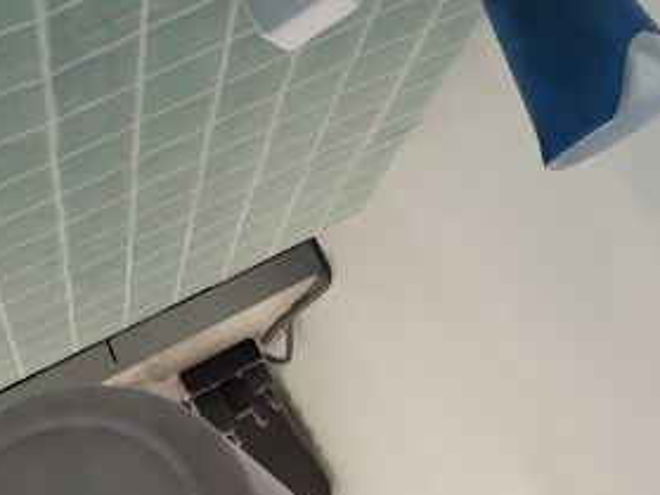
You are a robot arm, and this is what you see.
The range from the camera to the socket strip at pixel column 209, row 380 is 1286 millimetres.
The range from the camera to point column 415, row 235 is 958 millimetres.
The range from the camera to point column 34, row 429 is 198 millimetres.
The range from the camera to point column 285, row 380 is 1511 millimetres.
The range from the camera to point column 292, row 195 is 861 millimetres.
The range from the camera to point column 43, row 145 is 553 millimetres.
